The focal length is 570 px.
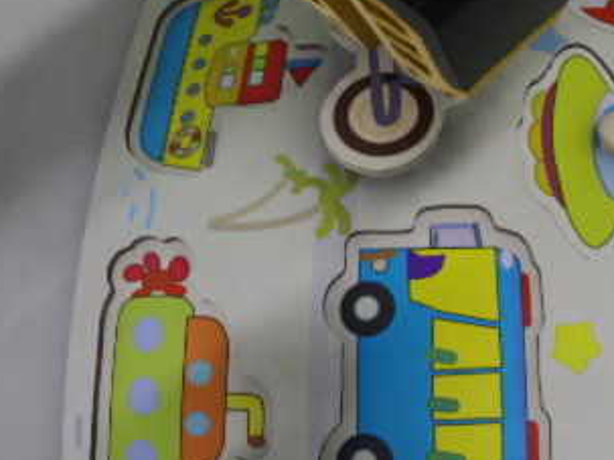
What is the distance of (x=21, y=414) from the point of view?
156 mm

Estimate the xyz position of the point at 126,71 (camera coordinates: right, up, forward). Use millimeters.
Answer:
(-63, 53, 185)

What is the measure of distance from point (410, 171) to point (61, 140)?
0.400 ft

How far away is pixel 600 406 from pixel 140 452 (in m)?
0.12

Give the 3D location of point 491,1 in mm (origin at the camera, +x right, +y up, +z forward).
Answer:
(28, 37, 83)

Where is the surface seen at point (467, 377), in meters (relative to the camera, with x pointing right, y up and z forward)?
(0.038, -0.036, 0.130)

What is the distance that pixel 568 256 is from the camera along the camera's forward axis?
132mm

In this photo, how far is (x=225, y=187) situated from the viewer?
0.523ft

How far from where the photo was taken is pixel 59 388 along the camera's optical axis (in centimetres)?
15.6

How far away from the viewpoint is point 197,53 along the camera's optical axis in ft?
0.61

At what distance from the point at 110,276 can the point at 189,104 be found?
58 millimetres

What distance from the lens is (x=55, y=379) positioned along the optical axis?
0.516ft

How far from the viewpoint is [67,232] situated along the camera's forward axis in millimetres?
174

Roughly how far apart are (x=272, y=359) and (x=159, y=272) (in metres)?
0.04

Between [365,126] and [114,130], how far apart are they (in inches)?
3.35

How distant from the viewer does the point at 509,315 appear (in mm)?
133

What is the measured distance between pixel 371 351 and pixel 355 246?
28 millimetres

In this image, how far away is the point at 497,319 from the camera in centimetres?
13.4
